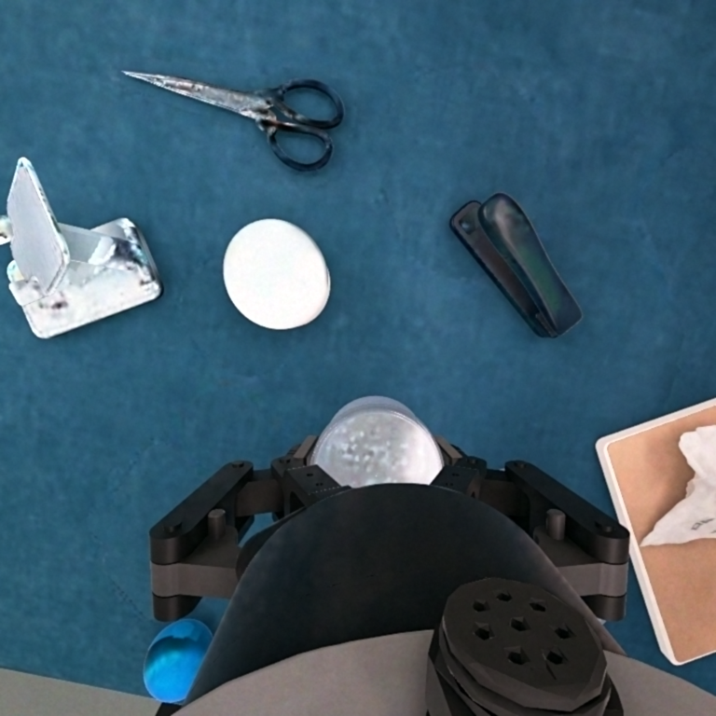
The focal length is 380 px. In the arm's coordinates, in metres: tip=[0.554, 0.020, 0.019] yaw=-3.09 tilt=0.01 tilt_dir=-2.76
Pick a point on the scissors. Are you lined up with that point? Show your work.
Scissors: pixel (248, 106)
Where the gripper would land: (373, 447)
Gap right in the picture ≈ -0.091 m
Gap up in the picture ≈ 0.234 m
Picture right, in the arm's axes = (cos(yaw), sin(yaw)) = (cos(-3.09), sin(-3.09)) = (-0.999, -0.052)
Picture up, in the arm's axes = (-sin(yaw), cos(yaw)) = (0.052, -0.999)
Move = gap right × picture right + gap up × picture up = -0.091 × (-0.999, -0.052) + 0.234 × (0.052, -0.999) = (0.103, -0.229) m
New position = tip + move = (0.554, 0.020) + (0.103, -0.229) = (0.657, -0.209) m
Length of the move = √(0.103² + (-0.229)²) = 0.251 m
Lined up (within 0.02 m)? 0.251 ≥ 0.02, so no
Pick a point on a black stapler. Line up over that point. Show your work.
Black stapler: pixel (513, 261)
Where the gripper would land: (373, 447)
Gap right in the picture ≈ 0.098 m
Gap up in the picture ≈ 0.114 m
Picture right, in the arm's axes = (cos(yaw), sin(yaw)) = (cos(-3.09), sin(-3.09)) = (-0.999, -0.052)
Picture up, in the arm's axes = (-sin(yaw), cos(yaw)) = (0.052, -0.999)
Move = gap right × picture right + gap up × picture up = 0.098 × (-0.999, -0.052) + 0.114 × (0.052, -0.999) = (-0.092, -0.119) m
New position = tip + move = (0.554, 0.020) + (-0.092, -0.119) = (0.462, -0.099) m
Length of the move = √((-0.092)² + (-0.119)²) = 0.150 m
Lined up to begin with (within 0.02 m)? 0.150 ≥ 0.02, so no
